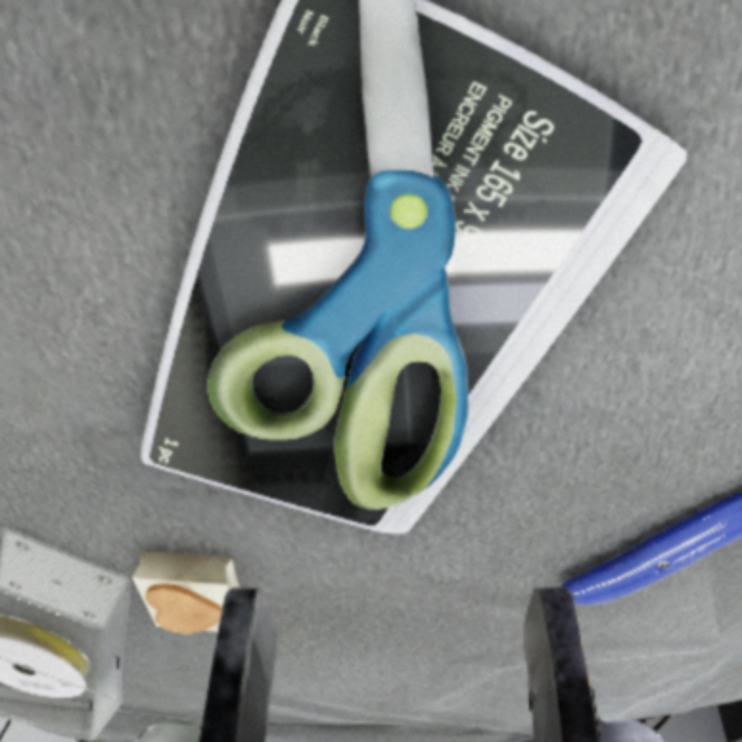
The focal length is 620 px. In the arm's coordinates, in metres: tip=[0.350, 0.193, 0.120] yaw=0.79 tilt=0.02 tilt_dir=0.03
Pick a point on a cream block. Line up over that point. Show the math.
Cream block: at (185, 585)
Going straight down, the gripper lands at: (393, 351)
Gap right in the image ≈ -0.106 m
Gap up in the image ≈ -0.149 m
Image right, in the arm's axes = (cos(yaw), sin(yaw)) = (cos(0.79), sin(0.79)) = (0.704, 0.710)
Image up, in the arm's axes = (-sin(yaw), cos(yaw)) = (-0.710, 0.704)
Move = gap right × image right + gap up × image up = -0.106 × (0.704, 0.710) + (-0.149) × (-0.710, 0.704) = (0.031, -0.180) m
New position = tip + move = (0.350, 0.193) + (0.031, -0.180) = (0.381, 0.013) m
Distance to move = √(0.031² + (-0.180)²) = 0.183 m
Lined up to begin with (within 0.02 m)? 0.183 ≥ 0.02, so no
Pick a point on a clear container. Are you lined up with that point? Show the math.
Clear container: at (71, 641)
Going straight down, the gripper lands at: (393, 351)
Gap right in the image ≈ -0.160 m
Gap up in the image ≈ -0.148 m
Image right, in the arm's axes = (cos(yaw), sin(yaw)) = (cos(0.79), sin(0.79)) = (0.704, 0.710)
Image up, in the arm's axes = (-sin(yaw), cos(yaw)) = (-0.710, 0.704)
Move = gap right × image right + gap up × image up = -0.160 × (0.704, 0.710) + (-0.148) × (-0.710, 0.704) = (-0.008, -0.218) m
New position = tip + move = (0.350, 0.193) + (-0.008, -0.218) = (0.342, -0.025) m
Distance to move = √((-0.008)² + (-0.218)²) = 0.218 m
Lined up (within 0.02 m)? 0.218 ≥ 0.02, so no
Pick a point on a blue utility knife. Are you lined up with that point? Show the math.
Blue utility knife: at (706, 537)
Going straight down, the gripper lands at: (393, 351)
Gap right in the image ≈ 0.158 m
Gap up in the image ≈ -0.124 m
Image right, in the arm's axes = (cos(yaw), sin(yaw)) = (cos(0.79), sin(0.79)) = (0.704, 0.710)
Image up, in the arm's axes = (-sin(yaw), cos(yaw)) = (-0.710, 0.704)
Move = gap right × image right + gap up × image up = 0.158 × (0.704, 0.710) + (-0.124) × (-0.710, 0.704) = (0.199, 0.025) m
New position = tip + move = (0.350, 0.193) + (0.199, 0.025) = (0.549, 0.218) m
Distance to move = √(0.199² + 0.025²) = 0.201 m
Lined up (within 0.02 m)? 0.201 ≥ 0.02, so no
